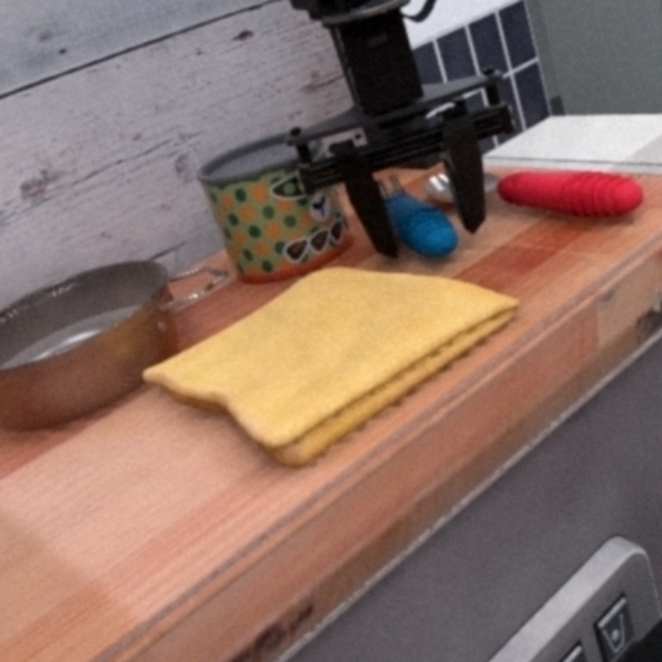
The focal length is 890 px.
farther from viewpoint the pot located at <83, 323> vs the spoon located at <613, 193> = the pot
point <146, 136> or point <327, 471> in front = point <327, 471>
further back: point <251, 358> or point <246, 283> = point <246, 283>
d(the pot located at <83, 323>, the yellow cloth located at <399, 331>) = 8 inches
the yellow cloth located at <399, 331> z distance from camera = 13 inches
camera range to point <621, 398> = 15 inches
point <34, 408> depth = 15 inches
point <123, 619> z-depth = 10 inches
